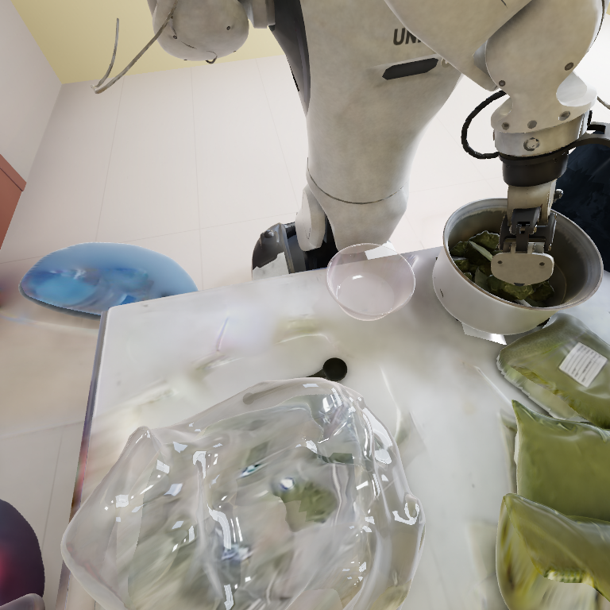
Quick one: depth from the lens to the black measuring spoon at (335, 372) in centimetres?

55.7

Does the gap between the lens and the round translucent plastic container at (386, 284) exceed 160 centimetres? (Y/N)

N

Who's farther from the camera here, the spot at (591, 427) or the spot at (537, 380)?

spot at (537, 380)

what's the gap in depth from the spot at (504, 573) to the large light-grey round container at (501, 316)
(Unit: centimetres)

14.5

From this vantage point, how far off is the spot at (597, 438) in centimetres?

42.2

